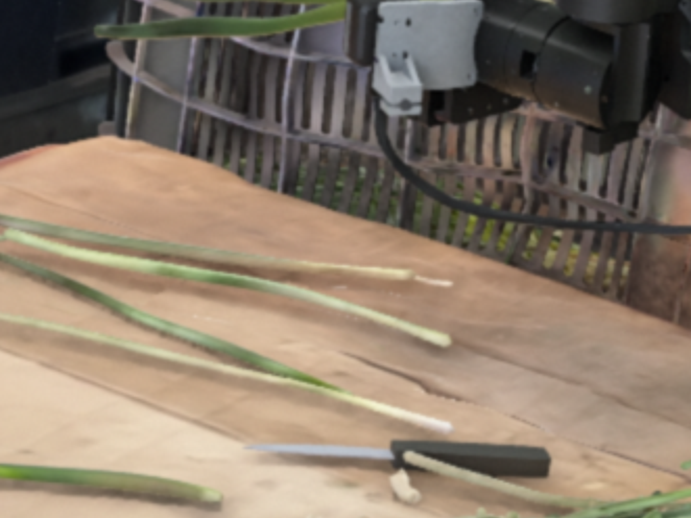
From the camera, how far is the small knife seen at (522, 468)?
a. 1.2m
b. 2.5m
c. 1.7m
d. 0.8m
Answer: c
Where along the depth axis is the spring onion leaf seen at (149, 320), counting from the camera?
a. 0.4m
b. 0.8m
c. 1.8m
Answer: c
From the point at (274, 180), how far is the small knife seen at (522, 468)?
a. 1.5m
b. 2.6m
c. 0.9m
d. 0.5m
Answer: c
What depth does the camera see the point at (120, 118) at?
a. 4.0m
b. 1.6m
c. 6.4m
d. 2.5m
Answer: d
